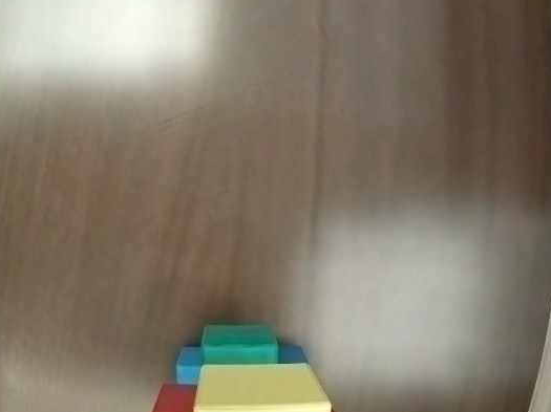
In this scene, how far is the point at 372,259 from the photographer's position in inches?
9.23

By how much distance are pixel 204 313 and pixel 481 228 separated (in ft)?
0.508

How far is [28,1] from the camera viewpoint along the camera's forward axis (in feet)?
0.708

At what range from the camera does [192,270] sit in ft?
0.739

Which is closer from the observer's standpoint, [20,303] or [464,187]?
[20,303]

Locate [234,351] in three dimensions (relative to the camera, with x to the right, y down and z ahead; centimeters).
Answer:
(-1.5, 5.5, 17.0)

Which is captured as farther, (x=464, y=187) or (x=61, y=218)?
(x=464, y=187)

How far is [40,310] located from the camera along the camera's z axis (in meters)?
0.217

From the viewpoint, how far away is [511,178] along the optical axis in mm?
243

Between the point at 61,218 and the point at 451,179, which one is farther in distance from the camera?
the point at 451,179

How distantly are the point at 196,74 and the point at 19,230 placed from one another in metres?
0.123

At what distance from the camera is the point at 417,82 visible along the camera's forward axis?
237mm

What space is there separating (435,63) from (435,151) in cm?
4.9

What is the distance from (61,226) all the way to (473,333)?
0.229 meters

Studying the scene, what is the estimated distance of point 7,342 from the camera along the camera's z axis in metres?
0.215

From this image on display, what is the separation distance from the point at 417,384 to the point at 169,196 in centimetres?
16.7

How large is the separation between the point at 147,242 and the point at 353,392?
0.437 feet

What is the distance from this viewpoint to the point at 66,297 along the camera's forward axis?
0.219 meters

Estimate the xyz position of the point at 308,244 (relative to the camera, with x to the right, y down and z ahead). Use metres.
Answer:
(0.016, 0.019, 0.231)

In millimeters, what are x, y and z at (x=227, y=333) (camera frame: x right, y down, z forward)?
(-19, 52, 184)

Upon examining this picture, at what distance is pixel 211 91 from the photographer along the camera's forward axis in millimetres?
226
